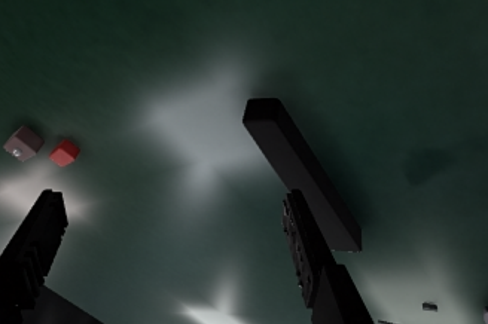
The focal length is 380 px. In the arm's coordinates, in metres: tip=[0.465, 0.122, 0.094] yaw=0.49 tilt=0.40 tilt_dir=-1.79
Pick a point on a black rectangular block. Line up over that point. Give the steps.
Black rectangular block: at (274, 127)
Going straight down, the gripper lands at: (220, 74)
Gap right in the picture ≈ 0.033 m
Gap up in the picture ≈ -0.013 m
Picture right, in the arm's axes = (cos(yaw), sin(yaw)) = (cos(0.49), sin(0.49)) = (0.882, 0.471)
Picture up, in the arm's axes = (-sin(yaw), cos(yaw)) = (-0.471, 0.882)
Move = gap right · picture right + gap up · picture up = 0.033 · (0.882, 0.471) + (-0.013) · (-0.471, 0.882) = (0.035, 0.004) m
New position = tip + move = (0.465, 0.122) + (0.035, 0.004) = (0.500, 0.126) m
Length of the move = √(0.035² + 0.004²) = 0.035 m
Lined up before the move (within 0.02 m)? 0.035 ≥ 0.02, so no
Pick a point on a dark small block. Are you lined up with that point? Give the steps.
Dark small block: at (23, 150)
Going straight down, the gripper lands at: (220, 74)
Gap right in the picture ≈ -0.143 m
Gap up in the picture ≈ -0.094 m
Picture right, in the arm's axes = (cos(yaw), sin(yaw)) = (cos(0.49), sin(0.49)) = (0.882, 0.471)
Picture up, in the arm's axes = (-sin(yaw), cos(yaw)) = (-0.471, 0.882)
Move = gap right · picture right + gap up · picture up = -0.143 · (0.882, 0.471) + (-0.094) · (-0.471, 0.882) = (-0.082, -0.150) m
New position = tip + move = (0.465, 0.122) + (-0.082, -0.150) = (0.383, -0.028) m
Length of the move = √((-0.082)² + (-0.150)²) = 0.171 m
Lined up (within 0.02 m)? 0.171 ≥ 0.02, so no
